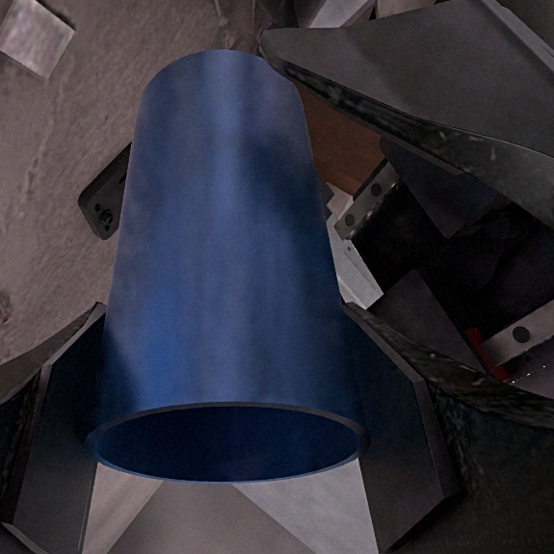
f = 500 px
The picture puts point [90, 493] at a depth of twelve centimetres.
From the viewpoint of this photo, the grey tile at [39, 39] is twenty-six centimetres away.
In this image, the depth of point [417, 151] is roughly fourteen centimetres.
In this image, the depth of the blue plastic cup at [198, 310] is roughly eleven centimetres.
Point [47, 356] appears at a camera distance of ten centimetres.
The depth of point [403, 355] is eleven centimetres.
